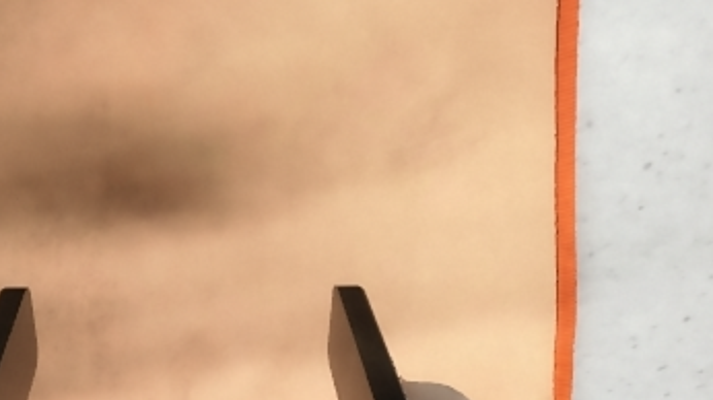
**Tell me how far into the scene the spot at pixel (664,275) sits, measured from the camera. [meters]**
0.232 meters

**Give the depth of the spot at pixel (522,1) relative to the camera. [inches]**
7.2 inches

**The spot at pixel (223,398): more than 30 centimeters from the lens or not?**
no

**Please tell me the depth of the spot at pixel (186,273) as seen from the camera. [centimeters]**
19.5 centimeters

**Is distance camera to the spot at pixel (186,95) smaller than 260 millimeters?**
yes

